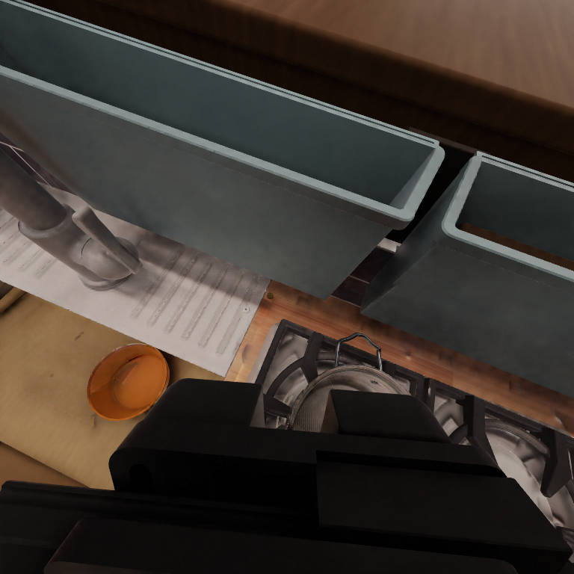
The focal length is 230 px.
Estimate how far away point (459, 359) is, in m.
0.23
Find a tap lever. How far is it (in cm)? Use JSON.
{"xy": [115, 257], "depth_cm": 17.4}
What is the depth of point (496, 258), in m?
0.08
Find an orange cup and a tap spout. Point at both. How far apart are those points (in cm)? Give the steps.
Orange cup: at (112, 395), depth: about 26.4 cm
Tap spout: at (19, 191), depth: about 13.9 cm
Difference in the image plane: about 18.9 cm
Depth difference = 26.4 - 13.9 = 12.5 cm
Distance = sqrt(difference in the image plane^2 + depth difference^2) = sqrt(18.9^2 + 12.5^2) = 22.7 cm
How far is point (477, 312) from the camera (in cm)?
11.9
